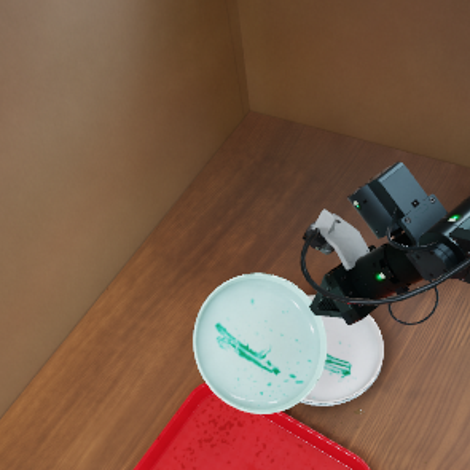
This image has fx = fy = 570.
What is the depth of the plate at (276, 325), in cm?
75.3
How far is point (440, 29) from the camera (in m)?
0.921
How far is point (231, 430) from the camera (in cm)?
86.3
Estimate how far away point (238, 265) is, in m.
1.042
